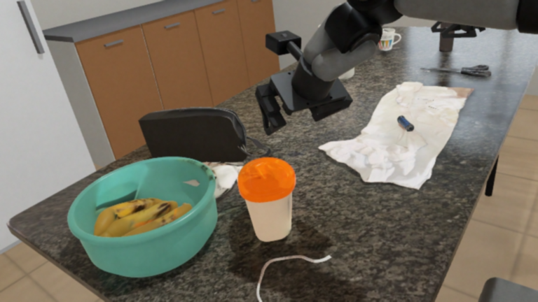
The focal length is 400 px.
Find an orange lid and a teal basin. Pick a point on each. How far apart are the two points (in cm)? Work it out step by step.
Orange lid: at (261, 180), depth ≈ 68.2 cm
Teal basin: at (157, 182), depth ≈ 83.2 cm
Difference in the image plane ≈ 22.2 cm
Depth difference = 83.2 - 68.2 = 15.0 cm
Straight-line distance = sqrt(difference in the image plane^2 + depth difference^2) = sqrt(22.2^2 + 15.0^2) = 26.8 cm
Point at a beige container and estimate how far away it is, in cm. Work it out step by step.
Position in the image: (271, 221)
Edges: (251, 221), (291, 214)
Size in the image = sqrt((291 - 251)^2 + (221 - 214)^2) = 41 px
Physical size ≈ 6.9 cm
Depth = focal length * physical size / size in the image = 400 * 6.9 / 41 = 67.3 cm
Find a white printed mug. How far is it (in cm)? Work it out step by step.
Position in the image: (384, 41)
Edges: (386, 50), (393, 28)
Size in the image = sqrt((393 - 386)^2 + (50 - 28)^2) = 23 px
Physical size ≈ 9.2 cm
Depth = focal length * physical size / size in the image = 400 * 9.2 / 23 = 160.0 cm
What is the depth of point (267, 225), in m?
0.672
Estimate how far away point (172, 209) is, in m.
0.780
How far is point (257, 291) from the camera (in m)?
0.596
